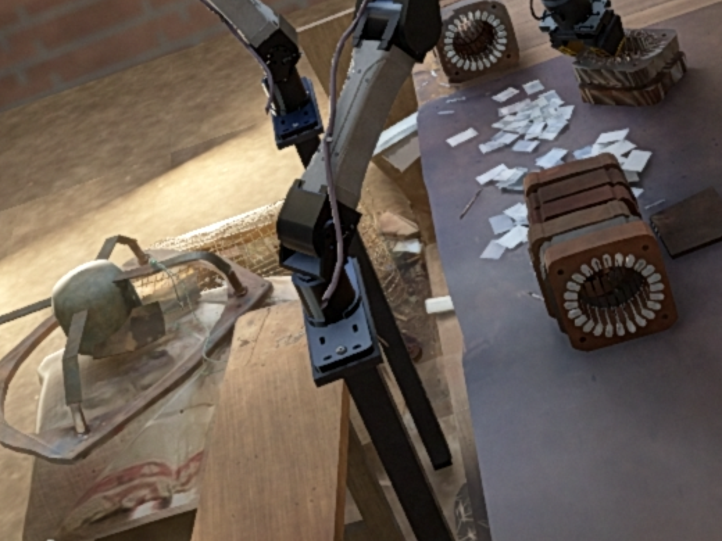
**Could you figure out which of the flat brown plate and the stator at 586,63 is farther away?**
The stator

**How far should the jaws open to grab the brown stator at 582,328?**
Around 0.1 m

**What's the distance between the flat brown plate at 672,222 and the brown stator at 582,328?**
Around 0.2 m

